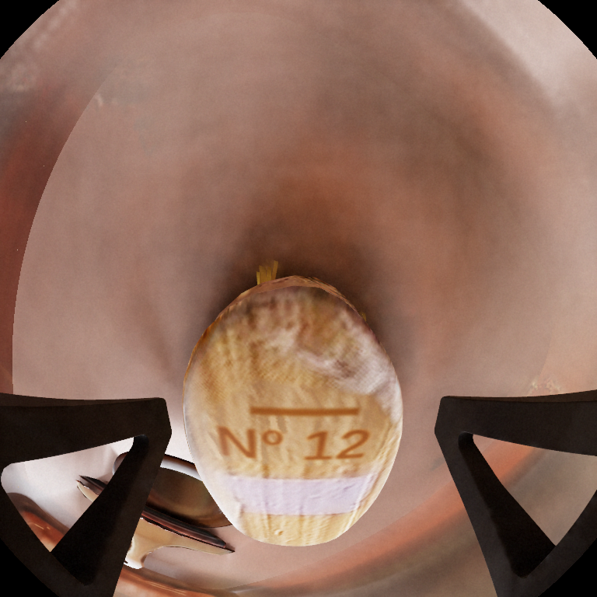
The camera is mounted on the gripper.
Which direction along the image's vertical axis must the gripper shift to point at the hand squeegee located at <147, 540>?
Down
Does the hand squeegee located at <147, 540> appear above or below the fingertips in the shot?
Below
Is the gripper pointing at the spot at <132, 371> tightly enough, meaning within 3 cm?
No
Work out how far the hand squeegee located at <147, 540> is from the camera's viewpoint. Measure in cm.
Approximately 11.0 cm
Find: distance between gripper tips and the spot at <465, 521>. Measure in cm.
Approximately 14.2 cm
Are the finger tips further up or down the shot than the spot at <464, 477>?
Up
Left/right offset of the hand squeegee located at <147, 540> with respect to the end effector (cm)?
11.1 cm to the left
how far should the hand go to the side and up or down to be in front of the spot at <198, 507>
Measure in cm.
7.1 cm to the left, 11.0 cm down
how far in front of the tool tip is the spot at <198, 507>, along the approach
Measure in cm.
Approximately 4.8 cm
